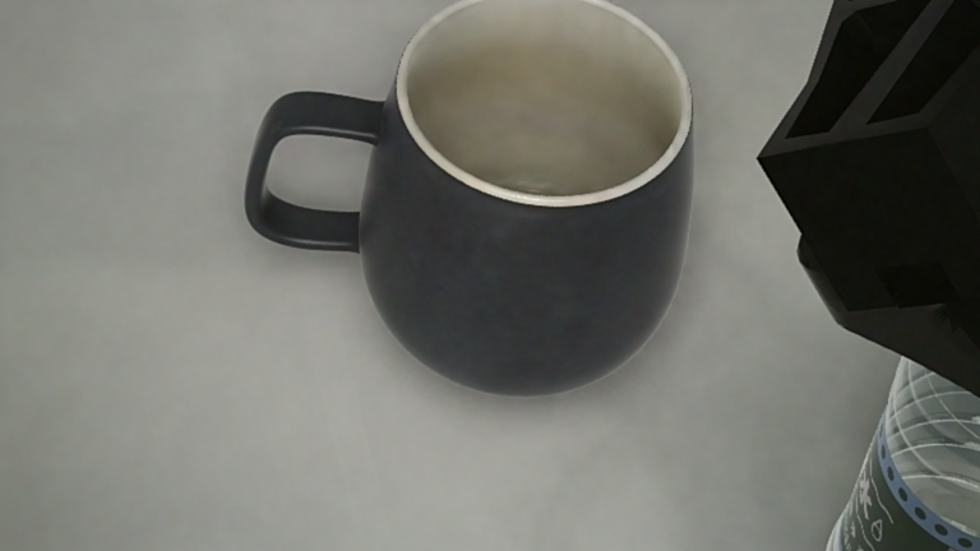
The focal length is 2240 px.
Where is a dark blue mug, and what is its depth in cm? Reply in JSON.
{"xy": [488, 115], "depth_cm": 65.5}
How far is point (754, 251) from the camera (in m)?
0.674
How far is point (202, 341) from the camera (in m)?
0.635
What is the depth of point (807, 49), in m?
0.729
